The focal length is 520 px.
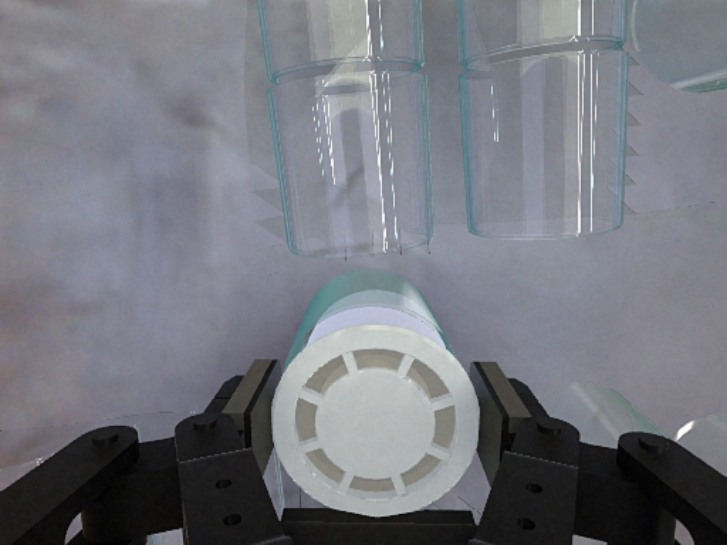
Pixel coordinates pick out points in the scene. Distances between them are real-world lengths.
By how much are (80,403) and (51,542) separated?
0.142m

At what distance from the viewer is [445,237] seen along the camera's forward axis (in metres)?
0.208

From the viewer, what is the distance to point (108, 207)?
0.715 feet

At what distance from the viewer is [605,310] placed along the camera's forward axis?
0.208 m

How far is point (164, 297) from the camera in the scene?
20.5 centimetres

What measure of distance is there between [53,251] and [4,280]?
1.9cm

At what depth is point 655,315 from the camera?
211 millimetres

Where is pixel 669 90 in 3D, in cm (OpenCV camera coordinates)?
(11.3, -6.7, 18.9)

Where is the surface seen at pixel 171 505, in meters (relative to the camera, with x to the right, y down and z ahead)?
(-0.039, 0.047, 0.103)

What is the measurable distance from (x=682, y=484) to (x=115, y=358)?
19.5cm

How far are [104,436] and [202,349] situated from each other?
0.095 m

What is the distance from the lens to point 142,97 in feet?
0.634

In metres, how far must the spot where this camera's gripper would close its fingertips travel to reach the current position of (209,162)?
0.101

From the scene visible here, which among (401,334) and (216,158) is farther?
(216,158)

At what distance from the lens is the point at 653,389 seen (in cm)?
22.0

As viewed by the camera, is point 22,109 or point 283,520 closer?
point 283,520

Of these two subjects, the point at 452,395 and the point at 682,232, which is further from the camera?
the point at 682,232

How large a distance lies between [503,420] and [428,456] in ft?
0.148

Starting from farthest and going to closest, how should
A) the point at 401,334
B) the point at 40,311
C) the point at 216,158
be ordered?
the point at 40,311 → the point at 216,158 → the point at 401,334

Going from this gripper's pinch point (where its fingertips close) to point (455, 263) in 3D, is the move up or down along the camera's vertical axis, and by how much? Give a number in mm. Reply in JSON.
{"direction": "up", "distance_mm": 40}

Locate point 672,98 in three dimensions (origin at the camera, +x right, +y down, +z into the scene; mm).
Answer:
(114, -64, 190)

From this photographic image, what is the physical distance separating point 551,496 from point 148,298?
178 mm

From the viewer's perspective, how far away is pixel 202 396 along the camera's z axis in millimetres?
204

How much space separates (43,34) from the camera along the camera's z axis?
178 millimetres

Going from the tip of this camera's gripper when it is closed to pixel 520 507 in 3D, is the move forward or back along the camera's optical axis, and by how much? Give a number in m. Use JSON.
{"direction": "back", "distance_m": 0.076}

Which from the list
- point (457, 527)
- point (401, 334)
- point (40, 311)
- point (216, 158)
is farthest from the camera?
point (40, 311)

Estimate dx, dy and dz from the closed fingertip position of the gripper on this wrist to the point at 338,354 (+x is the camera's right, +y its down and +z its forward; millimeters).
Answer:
(-10, -14, -16)
